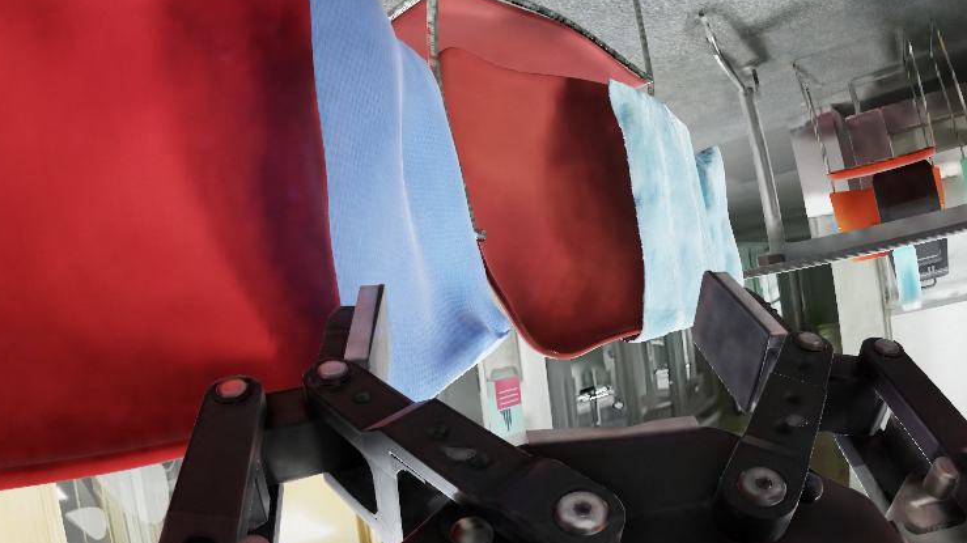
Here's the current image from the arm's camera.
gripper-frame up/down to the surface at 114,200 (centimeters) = up 1.8
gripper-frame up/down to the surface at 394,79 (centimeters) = up 4.2
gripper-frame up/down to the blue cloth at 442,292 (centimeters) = down 9.5
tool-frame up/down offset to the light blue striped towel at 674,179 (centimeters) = down 7.8
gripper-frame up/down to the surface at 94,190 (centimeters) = up 2.3
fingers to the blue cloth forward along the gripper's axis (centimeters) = 18.6
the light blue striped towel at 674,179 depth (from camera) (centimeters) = 55.8
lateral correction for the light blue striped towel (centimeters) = right 20.9
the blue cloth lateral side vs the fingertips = left
